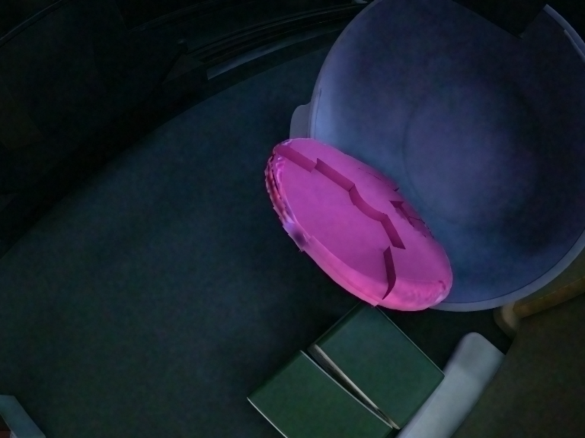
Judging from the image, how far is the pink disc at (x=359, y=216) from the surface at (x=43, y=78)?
I get 18.3cm.

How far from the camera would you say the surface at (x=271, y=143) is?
I'd say 15.4cm.

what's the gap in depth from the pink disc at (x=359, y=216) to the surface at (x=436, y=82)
That's about 3.1cm.

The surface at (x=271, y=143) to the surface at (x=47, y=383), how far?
I get 18.8cm.

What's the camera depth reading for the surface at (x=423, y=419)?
The camera is 7.7cm from the surface at (x=423, y=419).

